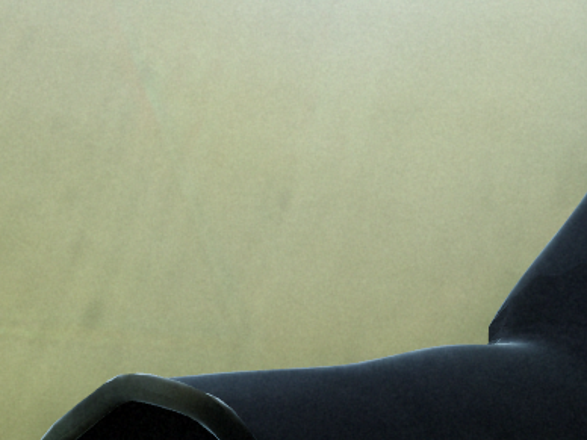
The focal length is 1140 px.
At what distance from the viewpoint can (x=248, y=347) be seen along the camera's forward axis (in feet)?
0.787

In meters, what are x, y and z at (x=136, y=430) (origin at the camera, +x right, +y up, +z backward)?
(-0.025, -0.033, -0.180)

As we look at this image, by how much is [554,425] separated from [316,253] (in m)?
0.098

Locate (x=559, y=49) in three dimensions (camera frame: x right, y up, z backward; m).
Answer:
(0.070, 0.045, -0.298)

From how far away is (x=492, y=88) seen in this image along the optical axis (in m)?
0.289

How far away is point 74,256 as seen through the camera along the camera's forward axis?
25.5 centimetres

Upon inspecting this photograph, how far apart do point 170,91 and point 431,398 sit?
147mm

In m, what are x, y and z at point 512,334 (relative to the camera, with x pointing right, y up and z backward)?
(0.039, -0.020, -0.201)

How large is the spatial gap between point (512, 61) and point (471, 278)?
0.237 ft

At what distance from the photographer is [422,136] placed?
0.913ft

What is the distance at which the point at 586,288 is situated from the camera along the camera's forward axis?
194mm

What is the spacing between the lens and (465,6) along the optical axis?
309 millimetres

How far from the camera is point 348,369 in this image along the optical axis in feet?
0.560

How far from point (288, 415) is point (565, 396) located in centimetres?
4.6

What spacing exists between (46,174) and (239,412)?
13.2 cm

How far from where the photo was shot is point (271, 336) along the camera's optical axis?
0.242 metres

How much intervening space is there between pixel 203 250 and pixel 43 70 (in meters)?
0.072

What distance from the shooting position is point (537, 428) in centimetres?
16.4
